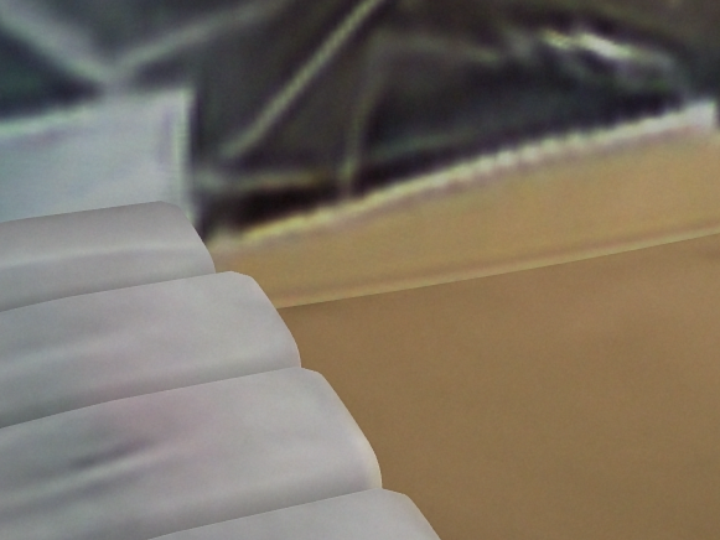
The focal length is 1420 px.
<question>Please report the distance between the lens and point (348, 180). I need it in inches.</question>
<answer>14.5 inches</answer>
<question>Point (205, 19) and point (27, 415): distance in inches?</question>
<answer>4.3 inches</answer>
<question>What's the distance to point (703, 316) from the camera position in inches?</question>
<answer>15.0 inches</answer>
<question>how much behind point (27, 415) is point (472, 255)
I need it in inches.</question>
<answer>4.5 inches</answer>
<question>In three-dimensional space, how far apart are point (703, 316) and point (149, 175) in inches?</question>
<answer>6.0 inches</answer>
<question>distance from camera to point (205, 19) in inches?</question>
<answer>13.2 inches</answer>
